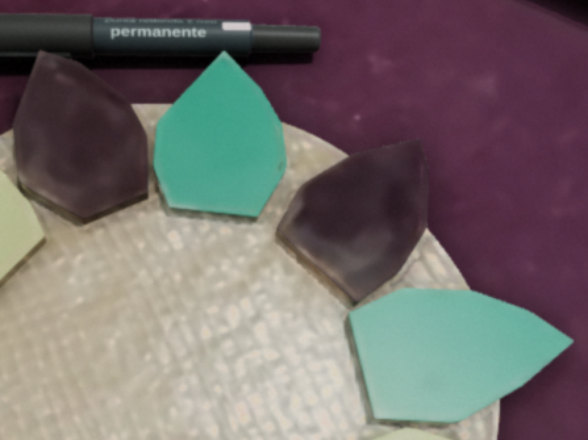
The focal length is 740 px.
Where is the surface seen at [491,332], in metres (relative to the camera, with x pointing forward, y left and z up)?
(0.242, -0.062, -0.036)

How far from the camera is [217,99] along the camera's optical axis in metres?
0.265

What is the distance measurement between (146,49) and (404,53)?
0.101m

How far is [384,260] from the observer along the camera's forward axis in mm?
247

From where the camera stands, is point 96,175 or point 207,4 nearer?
point 96,175

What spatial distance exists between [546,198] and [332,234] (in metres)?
0.086

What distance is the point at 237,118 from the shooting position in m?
0.263

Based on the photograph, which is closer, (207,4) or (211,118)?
(211,118)

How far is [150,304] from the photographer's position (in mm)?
236

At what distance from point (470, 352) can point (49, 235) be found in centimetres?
14.0

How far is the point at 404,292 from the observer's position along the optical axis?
24.4 cm

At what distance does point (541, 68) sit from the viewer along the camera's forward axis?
30.6 cm

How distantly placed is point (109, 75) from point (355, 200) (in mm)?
106

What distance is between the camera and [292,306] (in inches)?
9.53

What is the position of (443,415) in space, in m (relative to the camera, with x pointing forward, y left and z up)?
(0.229, -0.045, -0.059)

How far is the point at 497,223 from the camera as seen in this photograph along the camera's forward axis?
27.5 cm

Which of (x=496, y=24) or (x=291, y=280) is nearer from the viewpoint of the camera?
(x=291, y=280)

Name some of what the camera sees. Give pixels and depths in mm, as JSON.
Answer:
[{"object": "black marker", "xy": [16, 44], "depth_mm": 264}, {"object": "teal petal tile", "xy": [458, 338], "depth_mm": 240}, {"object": "dark purple petal tile", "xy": [362, 239], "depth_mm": 249}]
